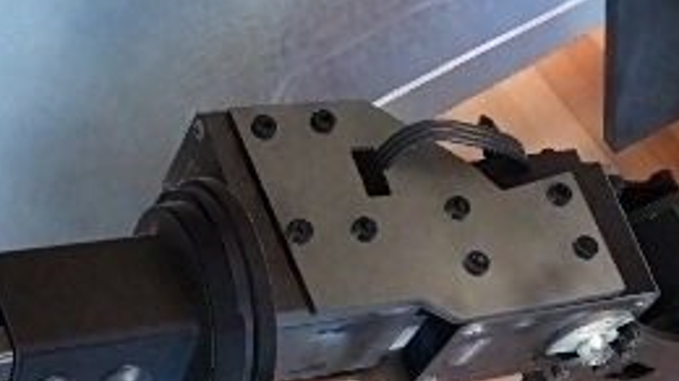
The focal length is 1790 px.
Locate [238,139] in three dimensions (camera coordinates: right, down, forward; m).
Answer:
(-0.018, -0.009, 0.330)

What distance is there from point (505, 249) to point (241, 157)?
0.172ft

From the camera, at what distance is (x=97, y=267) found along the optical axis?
0.311 meters

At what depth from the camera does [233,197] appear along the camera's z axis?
1.039ft

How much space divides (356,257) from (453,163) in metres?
0.032

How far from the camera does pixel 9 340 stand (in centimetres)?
29.7

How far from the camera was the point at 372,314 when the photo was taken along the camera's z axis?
324 millimetres

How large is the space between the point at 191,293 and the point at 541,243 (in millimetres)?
71

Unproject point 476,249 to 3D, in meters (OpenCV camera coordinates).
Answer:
(0.026, 0.011, 0.334)

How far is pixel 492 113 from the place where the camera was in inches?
28.93

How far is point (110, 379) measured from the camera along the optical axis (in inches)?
12.08

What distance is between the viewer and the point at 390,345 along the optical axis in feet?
1.117

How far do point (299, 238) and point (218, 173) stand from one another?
21 mm

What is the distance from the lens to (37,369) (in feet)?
0.978

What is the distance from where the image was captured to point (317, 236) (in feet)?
1.059

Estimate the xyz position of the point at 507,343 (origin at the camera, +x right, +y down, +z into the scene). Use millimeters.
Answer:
(33, 30, 345)
